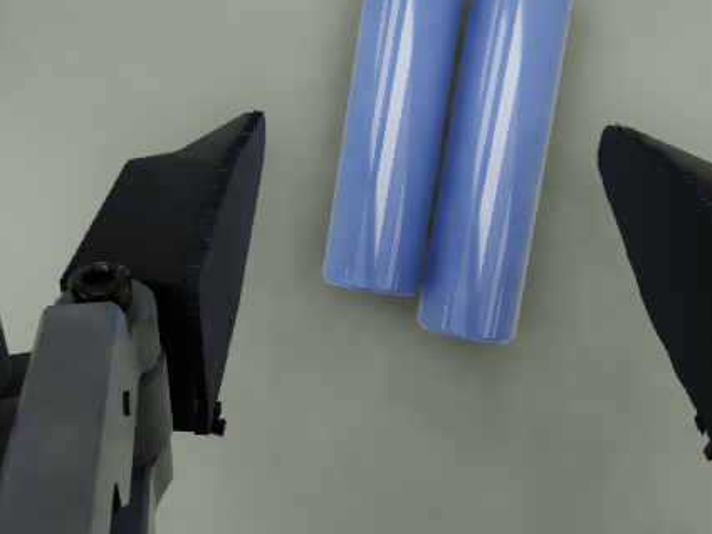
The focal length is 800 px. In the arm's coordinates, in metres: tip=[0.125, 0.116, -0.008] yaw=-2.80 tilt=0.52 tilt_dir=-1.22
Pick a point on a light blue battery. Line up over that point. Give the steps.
Light blue battery: pixel (408, 2)
Where the gripper would land: (424, 135)
Error right in the picture ≈ -0.003 m
Error up in the picture ≈ 0.023 m
Picture right, in the arm's axes = (cos(yaw), sin(yaw)) = (cos(-2.80), sin(-2.80)) = (-0.942, -0.335)
Picture up, in the arm's axes = (-sin(yaw), cos(yaw)) = (0.335, -0.942)
Move = error right × picture right + error up × picture up = -0.003 × (-0.942, -0.335) + 0.023 × (0.335, -0.942) = (0.011, -0.021) m
New position = tip + move = (0.125, 0.116) + (0.011, -0.021) = (0.136, 0.095) m
Length of the move = √(0.011² + (-0.021)²) = 0.024 m
Already lined up (within 0.02 m)? 0.024 ≥ 0.02, so no
